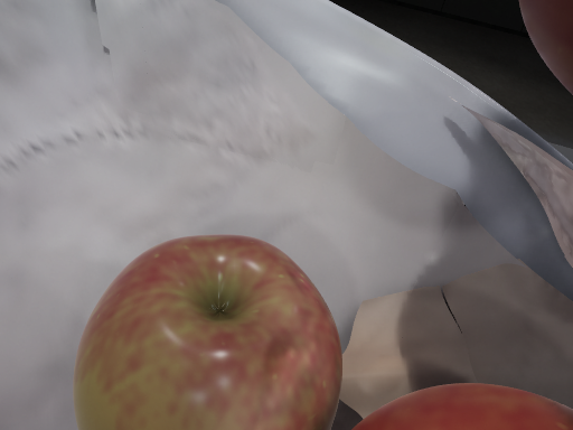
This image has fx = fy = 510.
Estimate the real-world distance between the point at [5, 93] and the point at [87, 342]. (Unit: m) about 0.088 m
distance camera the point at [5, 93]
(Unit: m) about 0.163 m
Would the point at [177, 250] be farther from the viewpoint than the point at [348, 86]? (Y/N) N
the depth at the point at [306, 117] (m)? about 0.203 m
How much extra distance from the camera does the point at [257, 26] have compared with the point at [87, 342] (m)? about 0.069 m
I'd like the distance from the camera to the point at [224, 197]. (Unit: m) about 0.201 m
